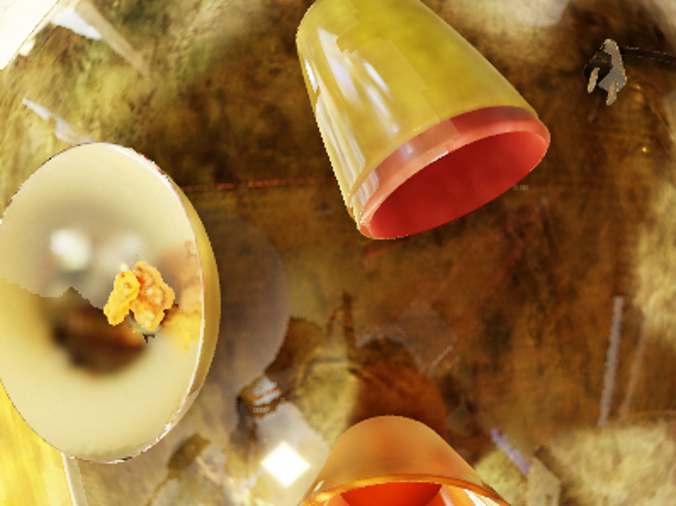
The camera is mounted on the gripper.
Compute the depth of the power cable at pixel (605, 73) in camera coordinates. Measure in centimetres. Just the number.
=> 16.0
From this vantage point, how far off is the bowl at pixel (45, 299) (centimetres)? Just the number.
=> 15.8
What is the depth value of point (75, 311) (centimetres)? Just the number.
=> 16.9
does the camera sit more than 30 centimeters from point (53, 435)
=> no
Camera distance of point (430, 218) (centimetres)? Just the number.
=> 16.4
